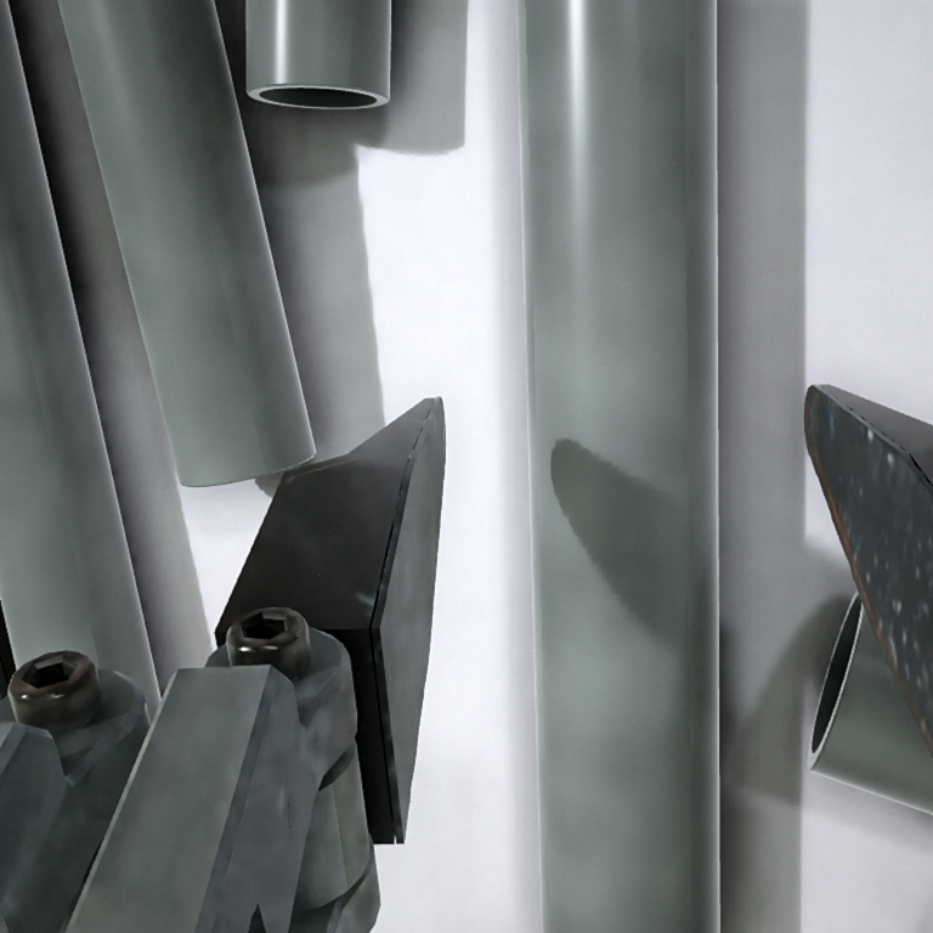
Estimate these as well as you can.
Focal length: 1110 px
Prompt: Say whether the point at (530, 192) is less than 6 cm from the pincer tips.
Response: yes

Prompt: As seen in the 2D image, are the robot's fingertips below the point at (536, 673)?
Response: no

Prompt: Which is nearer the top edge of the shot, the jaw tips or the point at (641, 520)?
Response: the jaw tips

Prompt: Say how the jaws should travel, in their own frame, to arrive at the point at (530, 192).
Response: 1.2 cm left / 2.1 cm up / 2.4 cm forward

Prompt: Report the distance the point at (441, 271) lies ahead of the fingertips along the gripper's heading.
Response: approximately 4.6 cm

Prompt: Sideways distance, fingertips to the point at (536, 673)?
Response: 0.9 cm left

